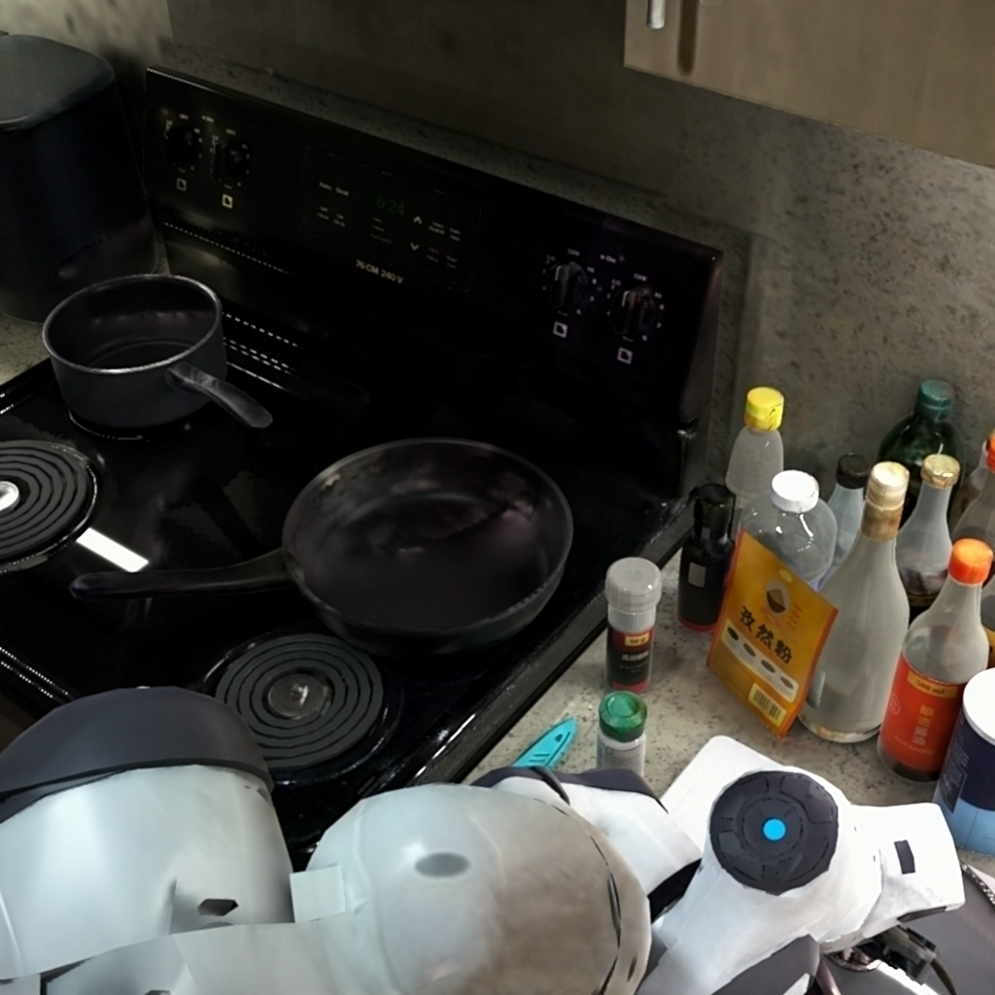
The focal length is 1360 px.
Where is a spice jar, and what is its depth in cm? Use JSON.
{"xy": [621, 629], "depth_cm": 122.8}
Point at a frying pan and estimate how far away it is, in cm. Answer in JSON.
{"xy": [429, 570], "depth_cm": 132.7}
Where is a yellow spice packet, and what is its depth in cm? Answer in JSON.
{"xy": [759, 651], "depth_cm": 122.9}
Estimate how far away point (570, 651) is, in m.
1.309
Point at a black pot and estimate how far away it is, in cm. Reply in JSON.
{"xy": [92, 348], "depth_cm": 161.6}
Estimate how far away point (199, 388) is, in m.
1.414
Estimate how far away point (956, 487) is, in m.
1.291
